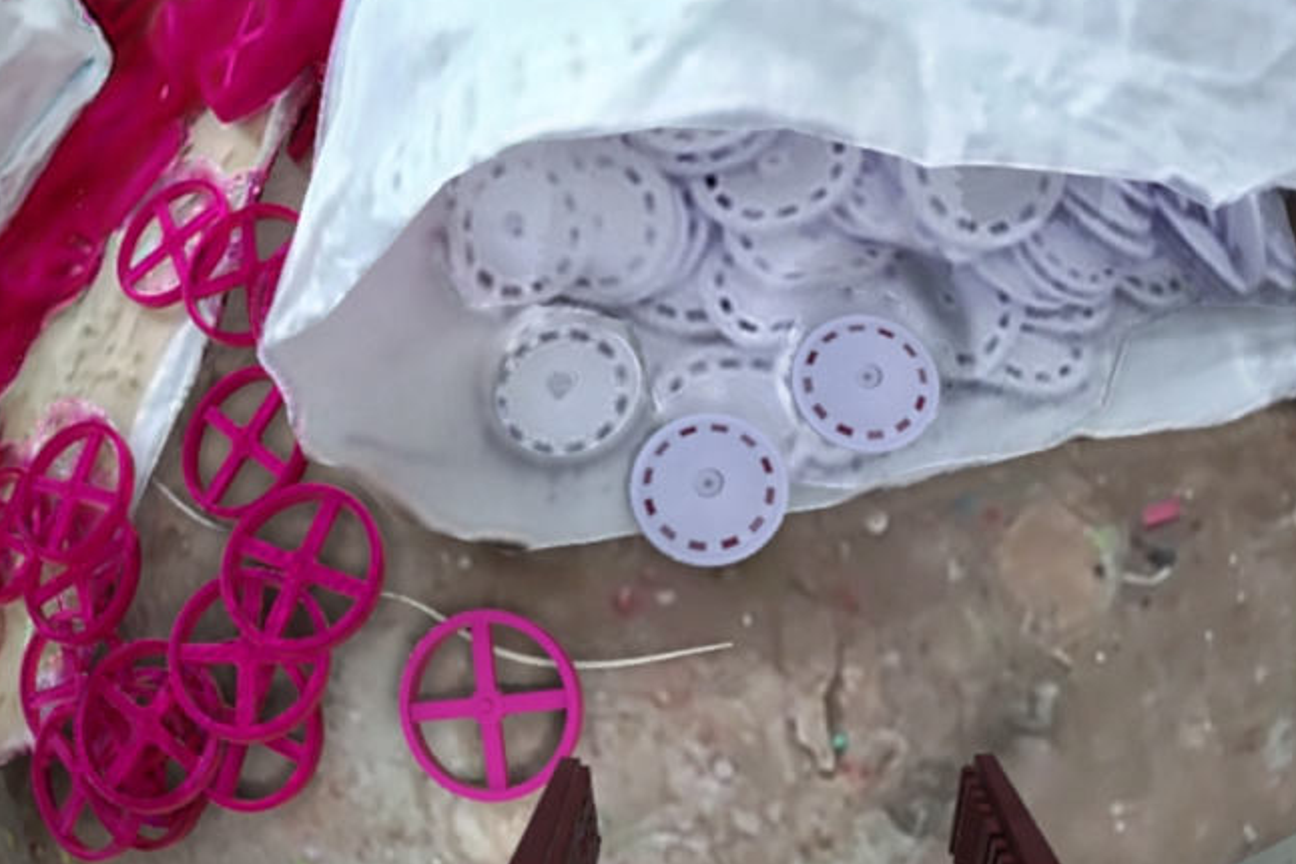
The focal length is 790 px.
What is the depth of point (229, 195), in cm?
27.9
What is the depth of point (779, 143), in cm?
24.7
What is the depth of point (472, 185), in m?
0.259
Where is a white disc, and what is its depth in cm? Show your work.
Position in the image: (719, 492)
Edge pixels: (629, 489), (788, 489)
Span in the image = 788 - 629 = 159 px
True span: about 5.2 cm
Distance from the camera = focal length * true span / span in the image = 790 * 5.2 / 159 = 25.8 cm
